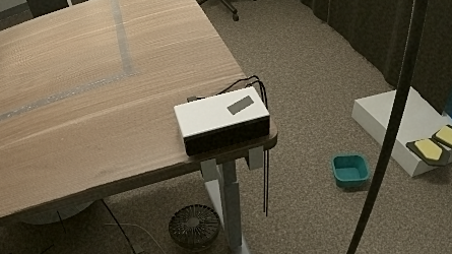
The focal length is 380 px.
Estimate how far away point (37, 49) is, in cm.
90.6
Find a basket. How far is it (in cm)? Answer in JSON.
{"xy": [345, 165], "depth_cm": 163.5}
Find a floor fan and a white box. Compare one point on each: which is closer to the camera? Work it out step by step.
Floor fan: pixel (190, 223), depth ~ 148.2 cm
White box: pixel (218, 114), depth ~ 58.0 cm
Comparison: 58.0 < 148.2
Answer: white box
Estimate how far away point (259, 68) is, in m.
2.202
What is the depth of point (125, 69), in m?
0.775
